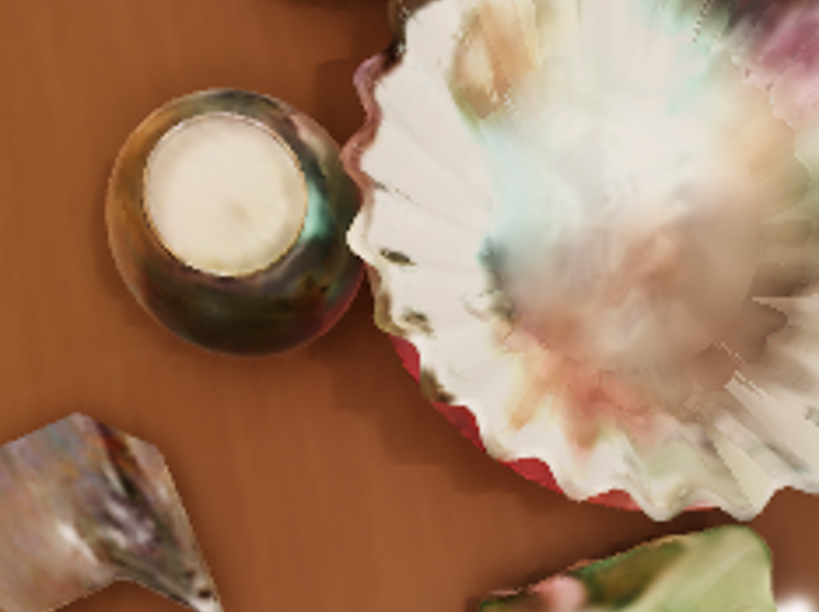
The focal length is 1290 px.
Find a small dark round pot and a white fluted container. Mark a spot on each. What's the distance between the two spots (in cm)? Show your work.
Small dark round pot: at (257, 319), depth ≈ 32.6 cm
White fluted container: at (677, 103), depth ≈ 35.1 cm
Offset in the image plane ≈ 12.7 cm
Depth offset = 35.1 − 32.6 = 2.5 cm
Total distance = √(offset in the image plane² + depth offset²) = √(12.7² + 2.5²) = 12.9 cm
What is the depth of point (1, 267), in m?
0.38
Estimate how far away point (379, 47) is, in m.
0.38
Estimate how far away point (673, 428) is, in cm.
31.5
